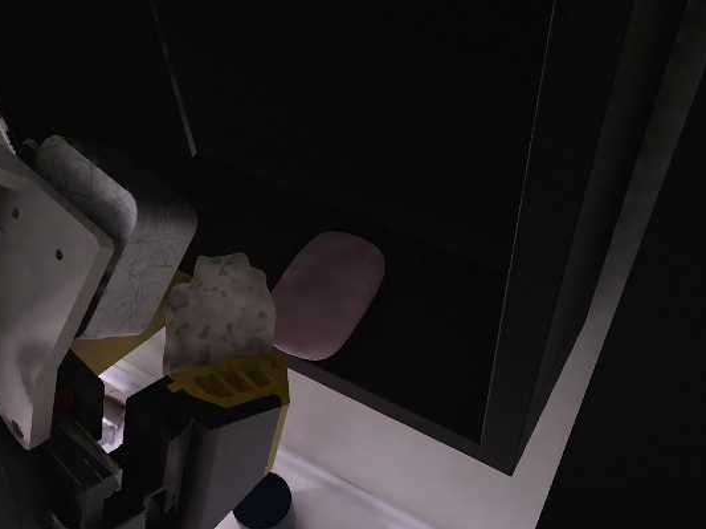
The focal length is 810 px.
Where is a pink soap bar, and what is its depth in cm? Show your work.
Location: (342, 291)
Opposite edges: (286, 270), (360, 319)
Apparent span = √((360 - 286)² + (319 - 270)²) = 89 px
Physical span ≈ 4.4 cm
Depth = focal length × physical span / apparent span = 810 × 4.4 / 89 = 40.0 cm
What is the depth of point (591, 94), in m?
0.184
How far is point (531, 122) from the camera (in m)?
0.317
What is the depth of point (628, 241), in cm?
34.0
